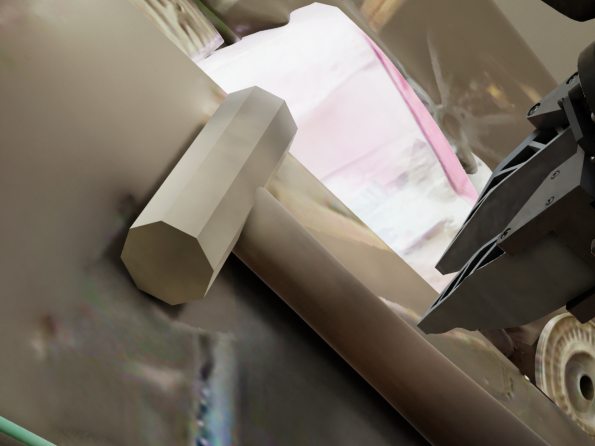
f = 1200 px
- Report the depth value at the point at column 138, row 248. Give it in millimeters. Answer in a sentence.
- From the lens, the point at column 138, row 248 is about 414 mm away.
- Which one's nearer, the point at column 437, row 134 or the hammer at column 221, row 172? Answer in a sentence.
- Of the hammer at column 221, row 172 and the point at column 437, row 134, the one nearer the lens is the hammer at column 221, row 172.
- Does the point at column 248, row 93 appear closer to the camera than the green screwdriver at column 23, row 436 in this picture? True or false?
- False
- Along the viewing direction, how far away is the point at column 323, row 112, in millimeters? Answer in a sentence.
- From the viewpoint of this photo, the point at column 323, row 112 is 1427 mm away.
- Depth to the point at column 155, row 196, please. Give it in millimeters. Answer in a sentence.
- The point at column 155, row 196 lies at roughly 427 mm from the camera.
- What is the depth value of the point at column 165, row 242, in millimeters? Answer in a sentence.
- In camera coordinates, the point at column 165, row 242 has a depth of 409 mm.
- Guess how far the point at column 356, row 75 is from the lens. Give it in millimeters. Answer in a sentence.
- The camera is separated from the point at column 356, row 75 by 1448 mm.
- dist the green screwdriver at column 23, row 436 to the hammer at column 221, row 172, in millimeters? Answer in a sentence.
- The vector from the green screwdriver at column 23, row 436 to the hammer at column 221, row 172 has a length of 132 mm.
